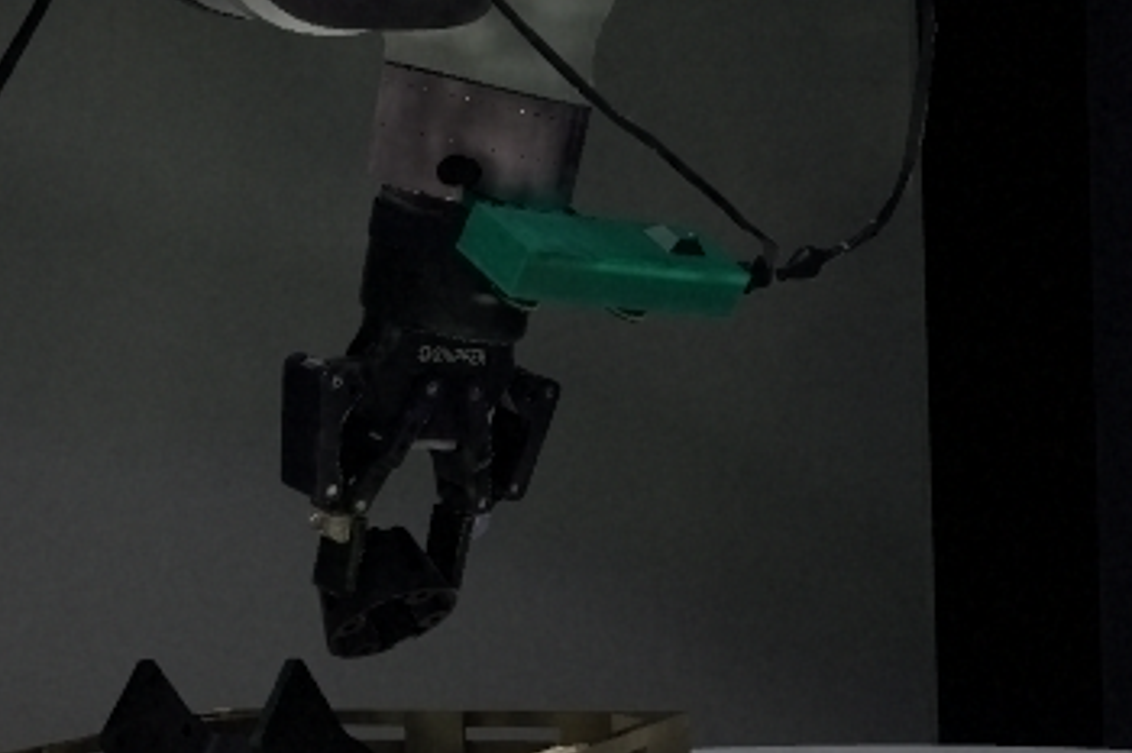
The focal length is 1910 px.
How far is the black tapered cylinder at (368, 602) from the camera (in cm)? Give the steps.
Physical span: about 5.9 cm
Edges: (323, 636), (430, 556)
Span in the image = sqrt((430 - 323)^2 + (636 - 556)^2) = 134 px
Distance = focal length * physical span / span in the image = 1910 * 5.9 / 134 = 84.1 cm
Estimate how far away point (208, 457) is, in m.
1.425
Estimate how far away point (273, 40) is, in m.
1.426
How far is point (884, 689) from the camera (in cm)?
164.2
